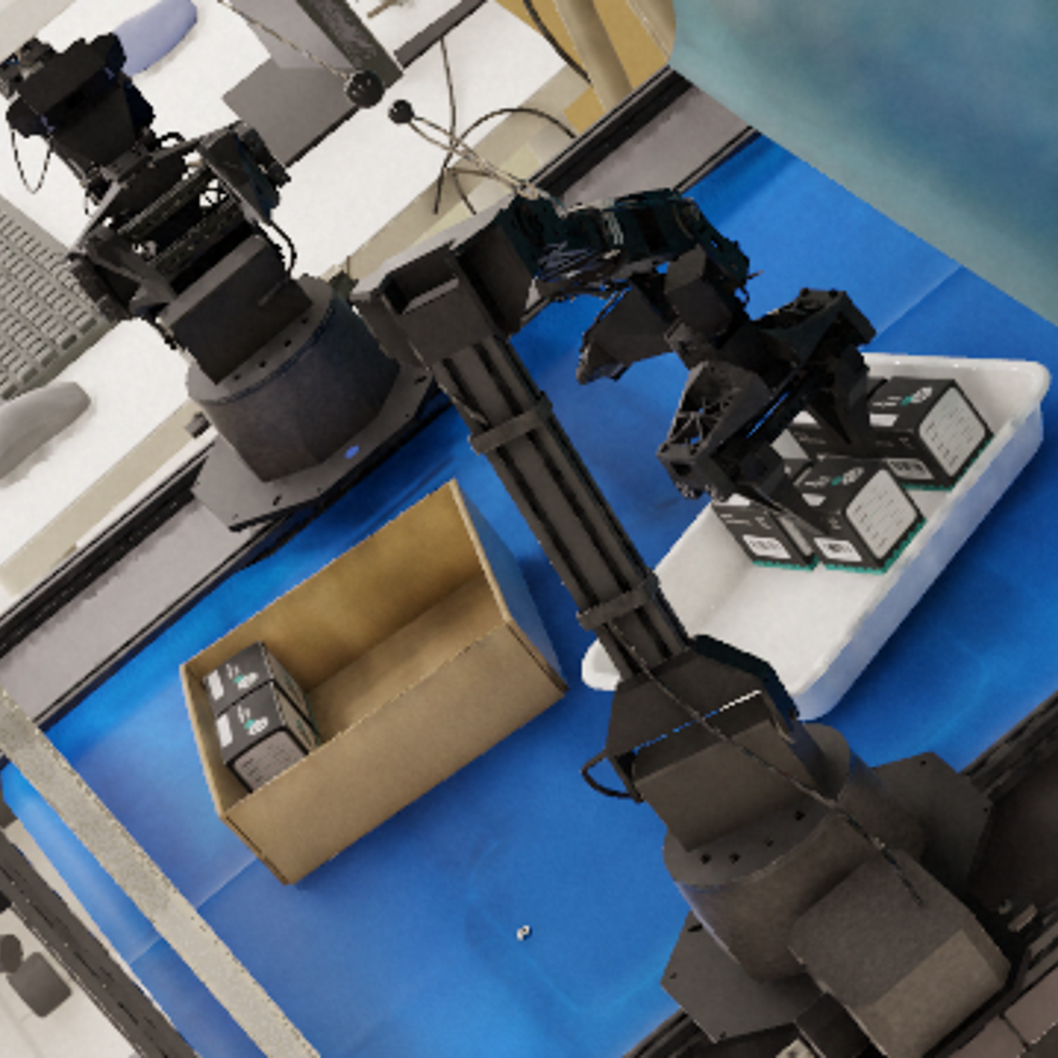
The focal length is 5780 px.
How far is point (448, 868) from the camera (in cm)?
358.5
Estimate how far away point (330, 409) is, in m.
3.98
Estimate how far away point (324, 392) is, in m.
3.98
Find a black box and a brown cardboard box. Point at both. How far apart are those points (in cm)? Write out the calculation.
Black box: at (260, 659), depth ≈ 379.7 cm
Brown cardboard box: at (445, 677), depth ≈ 363.3 cm
Gap in the image plane ≈ 13.5 cm
Depth gap = 379.7 − 363.3 = 16.4 cm
Straight-line distance = √(gap in the image plane² + depth gap²) = √(13.5² + 16.4²) = 21.2 cm
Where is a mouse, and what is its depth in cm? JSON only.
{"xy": [42, 415], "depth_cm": 440.0}
